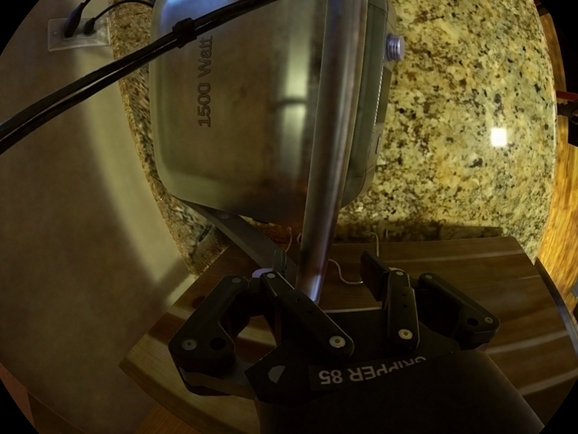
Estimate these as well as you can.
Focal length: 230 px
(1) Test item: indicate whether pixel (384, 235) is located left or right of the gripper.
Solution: right
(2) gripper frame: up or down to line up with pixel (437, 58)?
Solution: up
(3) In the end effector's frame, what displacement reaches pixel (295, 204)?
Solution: 19 mm to the left, then 31 mm up, then 51 mm forward
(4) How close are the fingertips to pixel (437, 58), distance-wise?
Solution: approximately 277 mm
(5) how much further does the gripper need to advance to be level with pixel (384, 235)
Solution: approximately 160 mm
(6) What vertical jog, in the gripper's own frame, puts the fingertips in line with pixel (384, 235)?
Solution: 39 mm down
